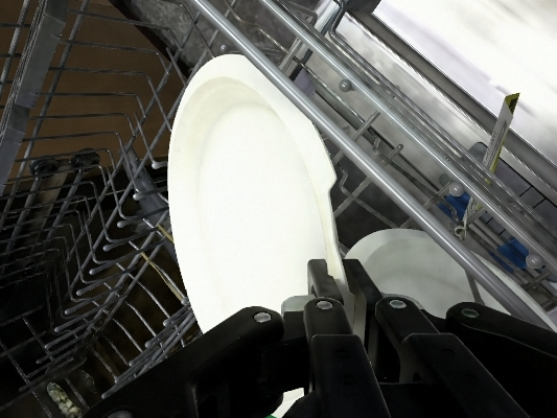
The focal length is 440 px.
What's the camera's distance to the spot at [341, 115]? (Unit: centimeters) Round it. 71 cm.
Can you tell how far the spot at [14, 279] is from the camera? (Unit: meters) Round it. 0.54 m.
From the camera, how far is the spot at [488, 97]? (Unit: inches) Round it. 23 in.
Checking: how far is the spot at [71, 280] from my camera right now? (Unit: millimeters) 744 mm.
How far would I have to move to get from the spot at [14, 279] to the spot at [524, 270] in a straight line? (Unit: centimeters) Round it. 67 cm.
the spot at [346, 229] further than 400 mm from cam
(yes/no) Yes.
